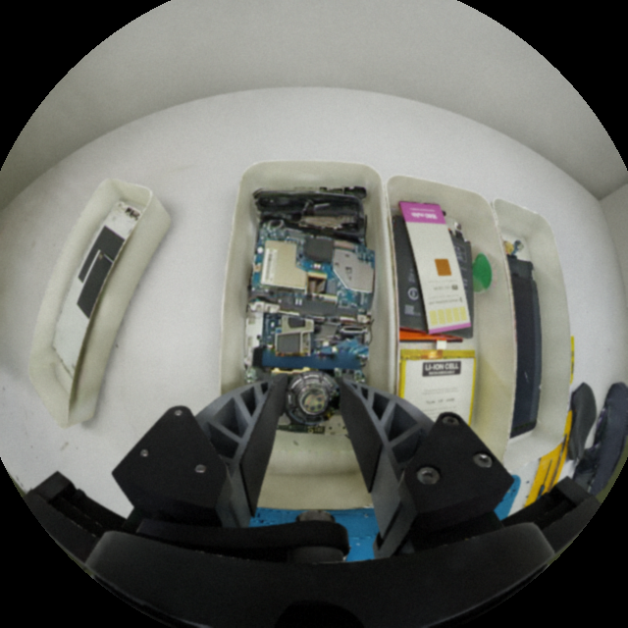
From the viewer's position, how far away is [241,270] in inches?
5.44

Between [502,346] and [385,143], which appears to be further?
[385,143]

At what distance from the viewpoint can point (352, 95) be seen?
0.633 feet

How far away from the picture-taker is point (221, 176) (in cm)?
17.0

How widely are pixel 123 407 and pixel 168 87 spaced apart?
0.362 m

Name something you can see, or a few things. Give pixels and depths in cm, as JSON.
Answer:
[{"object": "off-white plastic container", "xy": [75, 395], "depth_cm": 10.7}, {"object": "round speaker", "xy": [318, 405], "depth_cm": 10.7}, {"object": "blue circuit board", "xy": [343, 267], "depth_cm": 13.6}]

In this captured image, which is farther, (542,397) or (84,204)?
(84,204)

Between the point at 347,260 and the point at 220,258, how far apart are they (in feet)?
0.297

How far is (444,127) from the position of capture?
0.190m

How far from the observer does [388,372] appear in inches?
4.67

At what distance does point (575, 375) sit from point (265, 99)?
19.10 inches

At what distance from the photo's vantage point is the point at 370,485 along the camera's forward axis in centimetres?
6.0

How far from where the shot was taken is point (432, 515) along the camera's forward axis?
0.094 feet

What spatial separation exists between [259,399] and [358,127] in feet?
0.814

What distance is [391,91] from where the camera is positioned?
0.626 feet

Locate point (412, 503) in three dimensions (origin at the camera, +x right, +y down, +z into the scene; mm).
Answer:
(18, 35, 31)

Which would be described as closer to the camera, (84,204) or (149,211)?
(149,211)

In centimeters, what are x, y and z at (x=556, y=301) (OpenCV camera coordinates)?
(21.8, -1.1, 13.3)
